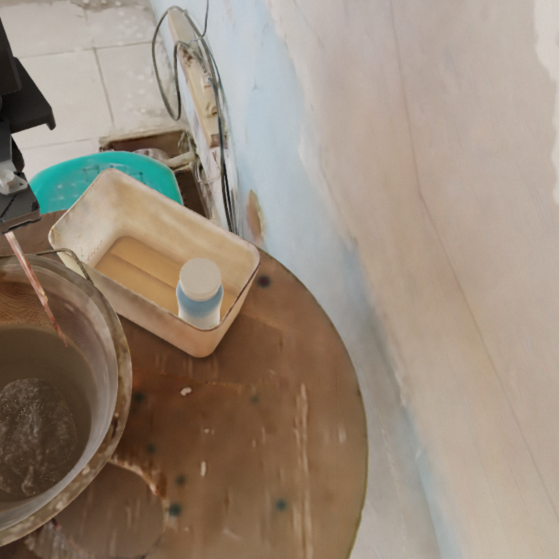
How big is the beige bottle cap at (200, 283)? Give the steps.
Real span ≈ 4.3 cm
Opposite edges: (200, 257), (200, 299)
Span in pixels = 299 - 257 = 42 px
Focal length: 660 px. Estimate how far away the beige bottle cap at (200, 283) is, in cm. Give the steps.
Depth = focal length * real span / span in pixels = 660 * 4.3 / 42 = 67.6 cm
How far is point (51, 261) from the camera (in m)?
0.634
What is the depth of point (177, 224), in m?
0.745
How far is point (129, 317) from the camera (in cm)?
76.8
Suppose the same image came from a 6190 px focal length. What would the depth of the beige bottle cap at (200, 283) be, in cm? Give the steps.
Depth = focal length * real span / span in pixels = 6190 * 4.3 / 42 = 633.7 cm
